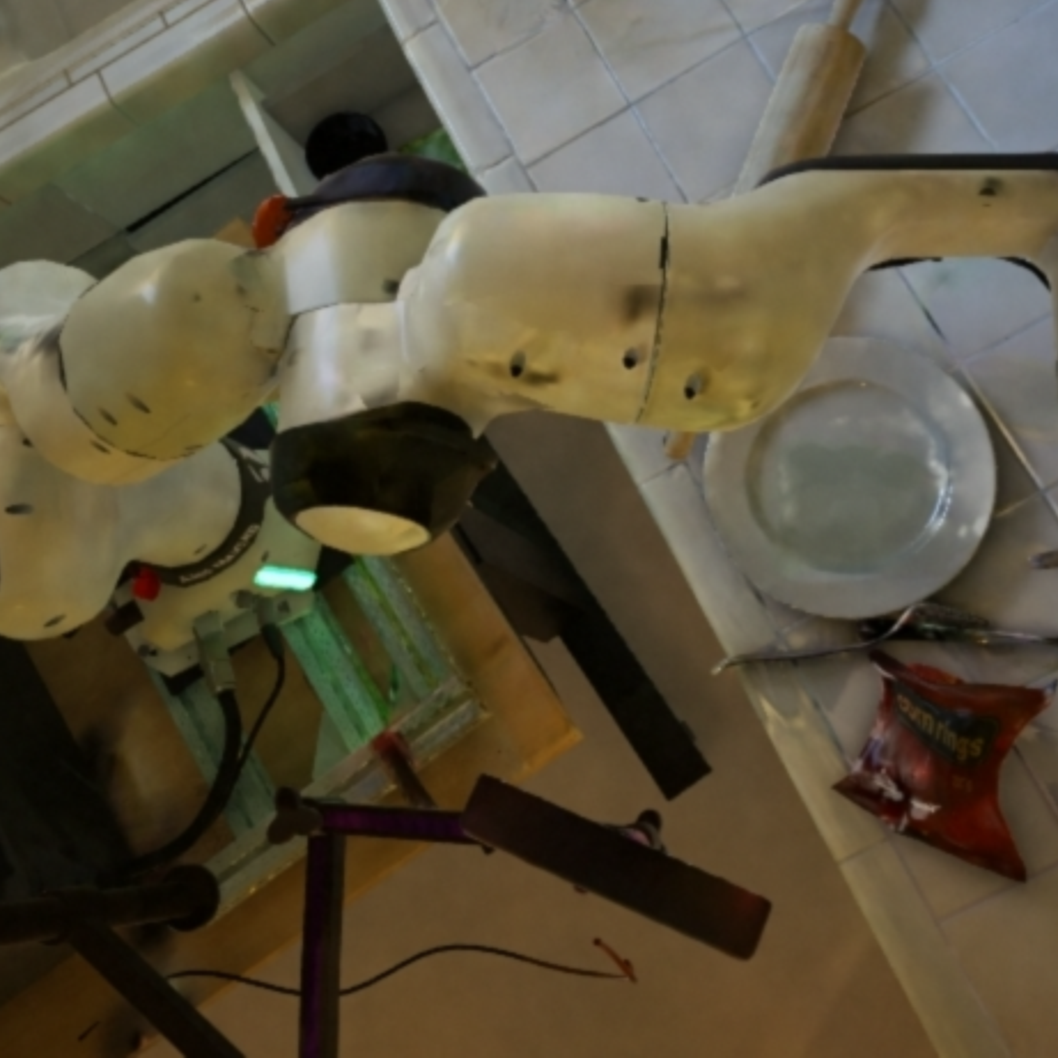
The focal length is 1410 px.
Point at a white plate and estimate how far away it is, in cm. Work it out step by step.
Location: (900, 446)
Edge pixels: (747, 575), (968, 394)
Size in pixels = √((968 - 747)² + (575 - 394)²) = 286 px
Physical size ≈ 20.9 cm
Distance from the camera = focal length × physical size / size in pixels = 1410 × 20.9 / 286 = 103.0 cm
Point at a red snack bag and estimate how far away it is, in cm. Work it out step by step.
Location: (921, 788)
Edge pixels: (926, 844), (954, 677)
Size in pixels = √((954 - 926)² + (844 - 677)²) = 169 px
Physical size ≈ 11.5 cm
Distance from the camera = focal length × physical size / size in pixels = 1410 × 11.5 / 169 = 95.9 cm
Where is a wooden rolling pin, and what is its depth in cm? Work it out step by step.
Location: (795, 106)
Edge pixels: (785, 62), (853, 89)
Size in pixels = √((853 - 785)² + (89 - 62)²) = 73 px
Physical size ≈ 5.8 cm
Distance from the camera = focal length × physical size / size in pixels = 1410 × 5.8 / 73 = 112.0 cm
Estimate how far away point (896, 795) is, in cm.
96.9
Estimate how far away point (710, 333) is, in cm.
63.3
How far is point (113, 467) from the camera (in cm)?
80.4
